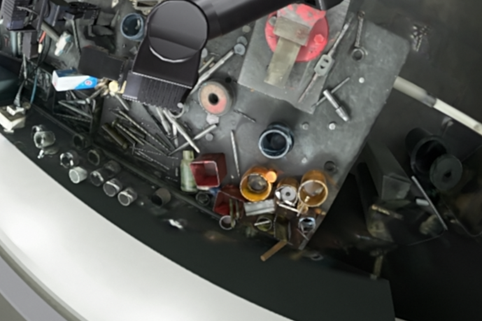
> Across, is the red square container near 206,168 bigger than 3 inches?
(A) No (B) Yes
B
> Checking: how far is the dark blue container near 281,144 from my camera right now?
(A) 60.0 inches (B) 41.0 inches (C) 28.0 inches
C
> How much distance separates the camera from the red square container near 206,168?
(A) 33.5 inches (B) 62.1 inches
A
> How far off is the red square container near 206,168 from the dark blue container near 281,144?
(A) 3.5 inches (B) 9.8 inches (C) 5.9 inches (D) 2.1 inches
B
